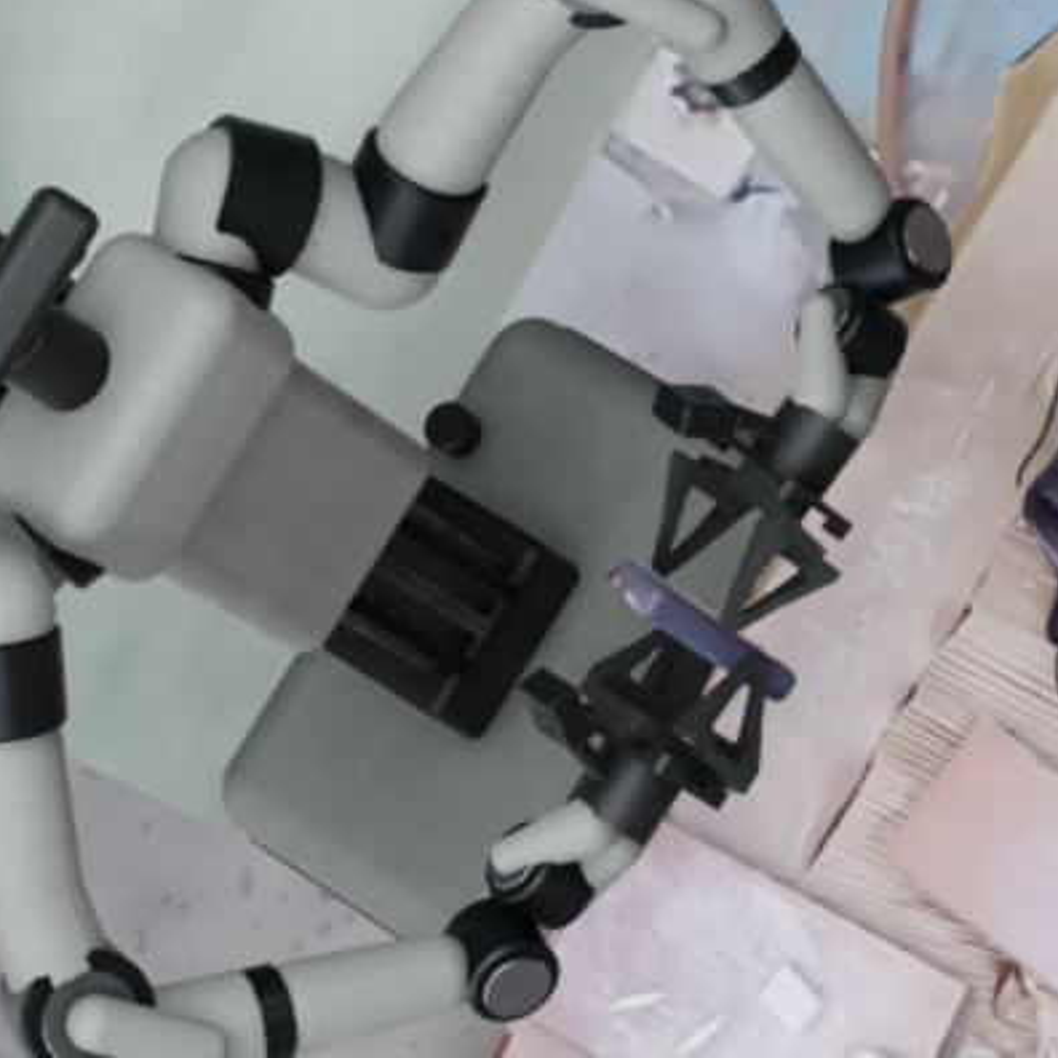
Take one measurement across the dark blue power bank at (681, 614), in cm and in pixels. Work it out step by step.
Real size ≈ 14.3 cm
Opposite edges: (612, 568), (792, 688)
Apparent size = √((792 - 612)² + (688 - 568)²) = 216 px
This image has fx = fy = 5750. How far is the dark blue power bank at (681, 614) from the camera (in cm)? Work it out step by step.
Distance = focal length × real size / apparent size = 5750 × 14.3 / 216 = 380.7 cm
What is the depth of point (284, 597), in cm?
389.6
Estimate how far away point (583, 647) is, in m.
4.459
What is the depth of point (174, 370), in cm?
362.4
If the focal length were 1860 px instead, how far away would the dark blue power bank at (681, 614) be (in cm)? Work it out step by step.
Distance = focal length × real size / apparent size = 1860 × 14.3 / 216 = 123.1 cm
